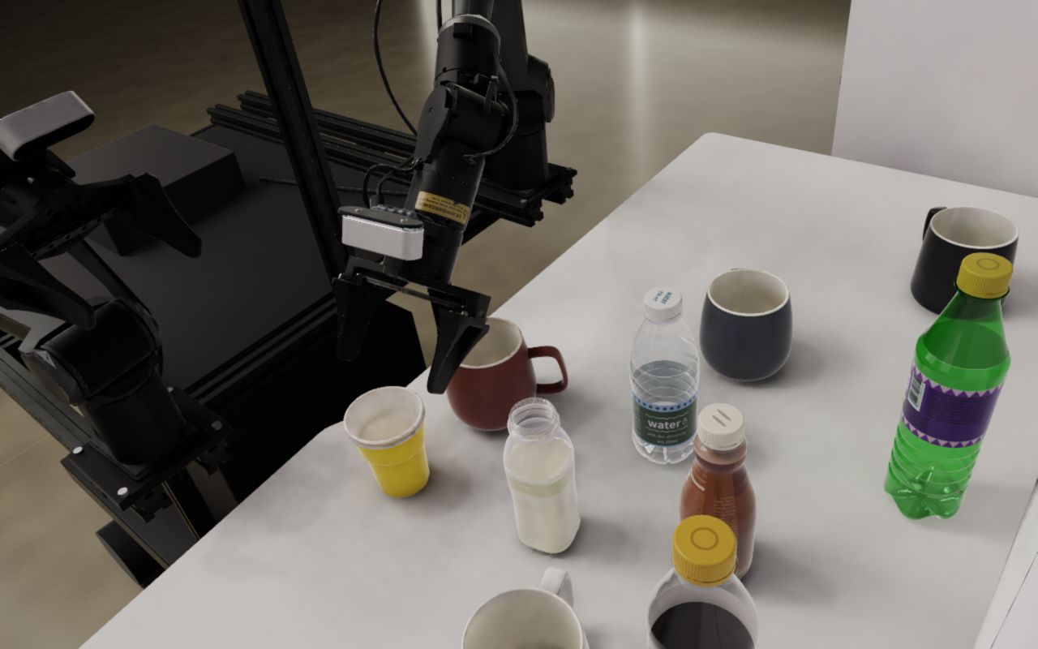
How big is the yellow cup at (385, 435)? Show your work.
Real span ≈ 10.2 cm
Opposite edges: (382, 387), (389, 495)
Span in the image = sqrt((389 - 382)^2 + (495 - 387)^2) = 108 px
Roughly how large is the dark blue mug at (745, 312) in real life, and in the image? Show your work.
Real span ≈ 11.6 cm
Opposite edges: (745, 268), (745, 381)
Span in the image = 381 - 268 = 113 px
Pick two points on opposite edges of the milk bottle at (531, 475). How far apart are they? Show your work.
Real span ≈ 5.6 cm
Opposite edges: (506, 478), (574, 472)
Span in the image = sqrt((574 - 506)^2 + (478 - 472)^2) = 68 px
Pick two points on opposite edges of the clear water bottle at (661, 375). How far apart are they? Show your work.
Real span ≈ 5.9 cm
Opposite edges: (629, 375), (698, 375)
Span in the image = 698 - 629 = 69 px
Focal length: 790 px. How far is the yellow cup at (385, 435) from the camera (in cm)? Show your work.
Depth = focal length * real span / span in the image = 790 * 10.2 / 108 = 74.6 cm
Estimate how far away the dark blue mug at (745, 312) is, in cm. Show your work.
Depth = focal length * real span / span in the image = 790 * 11.6 / 113 = 81.1 cm
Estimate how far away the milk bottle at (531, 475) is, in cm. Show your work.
Depth = focal length * real span / span in the image = 790 * 5.6 / 68 = 65.1 cm
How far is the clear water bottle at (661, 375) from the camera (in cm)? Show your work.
Depth = focal length * real span / span in the image = 790 * 5.9 / 69 = 67.6 cm
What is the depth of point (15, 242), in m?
0.590
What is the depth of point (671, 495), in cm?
70.9
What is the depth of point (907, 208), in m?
1.022
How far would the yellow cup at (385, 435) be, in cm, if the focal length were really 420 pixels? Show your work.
Depth = focal length * real span / span in the image = 420 * 10.2 / 108 = 39.7 cm
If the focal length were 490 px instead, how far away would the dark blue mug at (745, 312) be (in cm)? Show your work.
Depth = focal length * real span / span in the image = 490 * 11.6 / 113 = 50.3 cm
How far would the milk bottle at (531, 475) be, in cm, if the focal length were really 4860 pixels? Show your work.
Depth = focal length * real span / span in the image = 4860 * 5.6 / 68 = 400.2 cm
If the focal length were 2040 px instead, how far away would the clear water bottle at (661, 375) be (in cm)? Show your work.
Depth = focal length * real span / span in the image = 2040 * 5.9 / 69 = 174.4 cm
